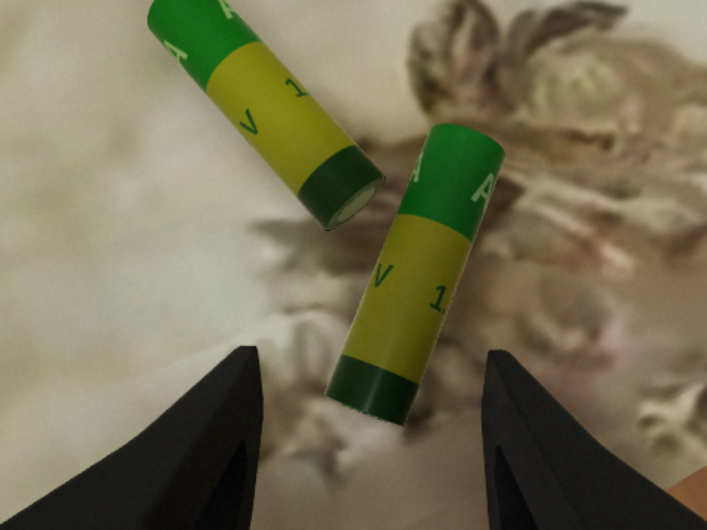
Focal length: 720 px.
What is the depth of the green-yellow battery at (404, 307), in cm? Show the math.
Actual size ~ 4.9 cm
Edges: (362, 413), (475, 131)
Apparent size = sqrt((475 - 362)**2 + (413 - 131)**2) = 304 px
Distance = focal length * actual size / apparent size = 720 * 4.9 / 304 = 11.6 cm
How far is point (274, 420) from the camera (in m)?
0.123
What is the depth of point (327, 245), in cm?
12.9
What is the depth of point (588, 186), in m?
0.131
